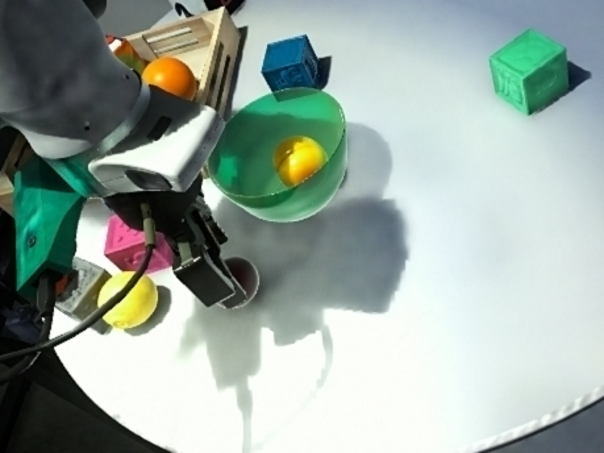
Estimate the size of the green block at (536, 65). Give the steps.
True size ≈ 8.6 cm
Edge pixels: (497, 94), (564, 46)
Apparent size = √((564 - 497)² + (94 - 46)²) = 82 px
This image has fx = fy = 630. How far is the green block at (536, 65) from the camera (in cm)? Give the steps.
Distance = focal length × true size / apparent size = 630 × 8.6 / 82 = 66.1 cm
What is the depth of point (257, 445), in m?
0.538
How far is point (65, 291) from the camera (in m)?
0.656
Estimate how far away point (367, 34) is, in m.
0.831
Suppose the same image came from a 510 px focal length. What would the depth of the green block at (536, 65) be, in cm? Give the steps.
Distance = focal length × true size / apparent size = 510 × 8.6 / 82 = 53.5 cm
